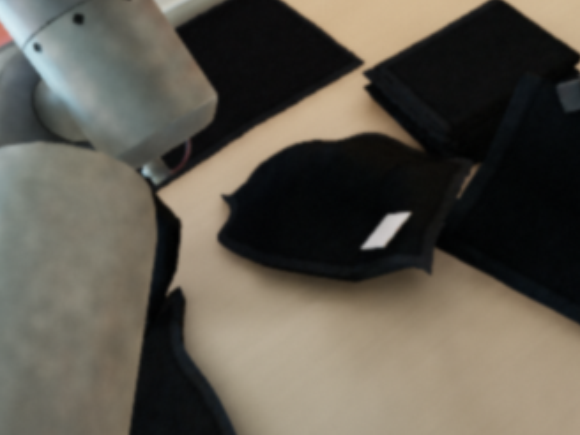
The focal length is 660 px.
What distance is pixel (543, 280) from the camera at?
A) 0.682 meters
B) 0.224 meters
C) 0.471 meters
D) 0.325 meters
C
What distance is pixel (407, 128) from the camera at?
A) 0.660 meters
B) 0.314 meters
A
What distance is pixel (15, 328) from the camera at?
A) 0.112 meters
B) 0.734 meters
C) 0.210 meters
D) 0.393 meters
C
